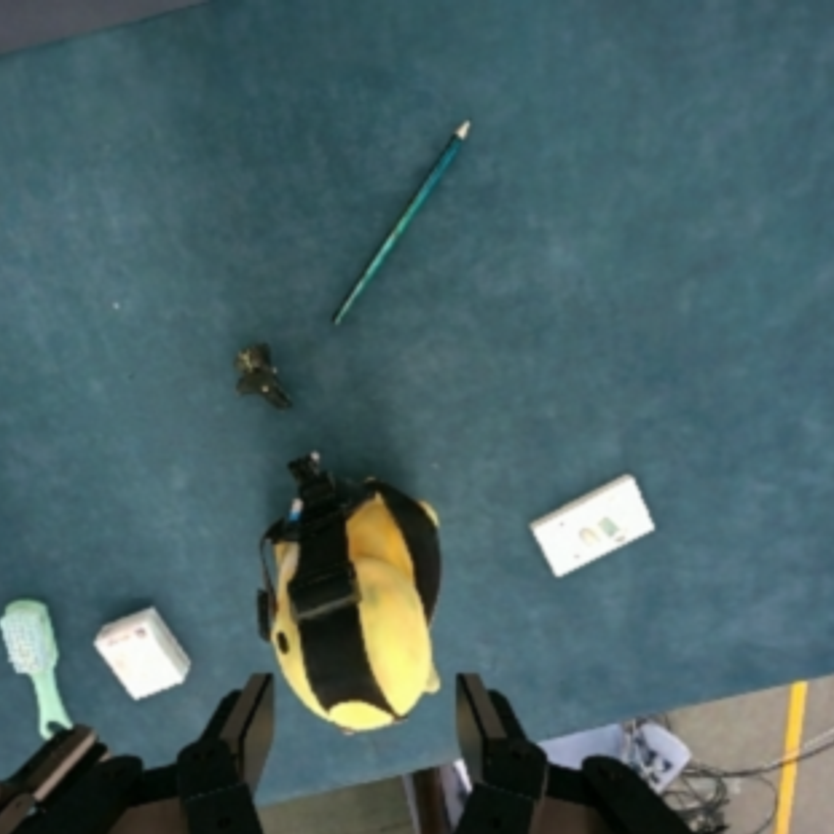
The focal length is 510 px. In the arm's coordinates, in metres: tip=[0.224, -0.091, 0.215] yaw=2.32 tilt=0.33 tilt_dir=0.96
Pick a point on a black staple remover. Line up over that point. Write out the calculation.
Black staple remover: at (269, 390)
Spot straight below the gripper: (346, 428)
Gap right in the picture ≈ -0.059 m
Gap up in the picture ≈ 0.040 m
Picture right, in the arm's axes = (cos(yaw), sin(yaw)) = (cos(2.32), sin(2.32)) = (-0.681, 0.732)
Picture up, in the arm's axes = (-sin(yaw), cos(yaw)) = (-0.732, -0.681)
Move = gap right × picture right + gap up × picture up = -0.059 × (-0.681, 0.732) + 0.040 × (-0.732, -0.681) = (0.011, -0.070) m
Target = tip + move = (0.224, -0.091) + (0.011, -0.070) = (0.235, -0.161) m
Length of the move = √(0.011² + (-0.070)²) = 0.071 m
Lined up to begin with (within 0.02 m)? 0.071 ≥ 0.02, so no
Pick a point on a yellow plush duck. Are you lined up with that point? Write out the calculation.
Yellow plush duck: at (408, 650)
Spot straight below the gripper: (346, 428)
Gap right in the picture ≈ 0.029 m
Gap up in the picture ≈ -0.070 m
Picture right, in the arm's axes = (cos(yaw), sin(yaw)) = (cos(2.32), sin(2.32)) = (-0.681, 0.732)
Picture up, in the arm's axes = (-sin(yaw), cos(yaw)) = (-0.732, -0.681)
Move = gap right × picture right + gap up × picture up = 0.029 × (-0.681, 0.732) + (-0.070) × (-0.732, -0.681) = (0.031, 0.069) m
Target = tip + move = (0.224, -0.091) + (0.031, 0.069) = (0.255, -0.022) m
Length of the move = √(0.031² + 0.069²) = 0.076 m
Lined up (within 0.02 m)? 0.076 ≥ 0.02, so no
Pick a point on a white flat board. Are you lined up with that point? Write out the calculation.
White flat board: at (575, 521)
Spot straight below the gripper: (346, 428)
Gap right in the picture ≈ 0.206 m
Gap up in the picture ≈ -0.091 m
Picture right, in the arm's axes = (cos(yaw), sin(yaw)) = (cos(2.32), sin(2.32)) = (-0.681, 0.732)
Picture up, in the arm's axes = (-sin(yaw), cos(yaw)) = (-0.732, -0.681)
Move = gap right × picture right + gap up × picture up = 0.206 × (-0.681, 0.732) + (-0.091) × (-0.732, -0.681) = (-0.074, 0.213) m
Target = tip + move = (0.224, -0.091) + (-0.074, 0.213) = (0.150, 0.122) m
Length of the move = √((-0.074)² + 0.213²) = 0.225 m
Lined up (within 0.02 m)? 0.225 ≥ 0.02, so no
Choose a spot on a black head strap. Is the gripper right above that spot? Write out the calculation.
Black head strap: at (320, 505)
Spot straight below the gripper: (346, 428)
Gap right in the picture ≈ -0.021 m
Gap up in the picture ≈ -0.033 m
Picture right, in the arm's axes = (cos(yaw), sin(yaw)) = (cos(2.32), sin(2.32)) = (-0.681, 0.732)
Picture up, in the arm's axes = (-sin(yaw), cos(yaw)) = (-0.732, -0.681)
Move = gap right × picture right + gap up × picture up = -0.021 × (-0.681, 0.732) + (-0.033) × (-0.732, -0.681) = (0.038, 0.007) m
Target = tip + move = (0.224, -0.091) + (0.038, 0.007) = (0.262, -0.084) m
Length of the move = √(0.038² + 0.007²) = 0.039 m
Lined up (within 0.02 m)? 0.039 ≥ 0.02, so no
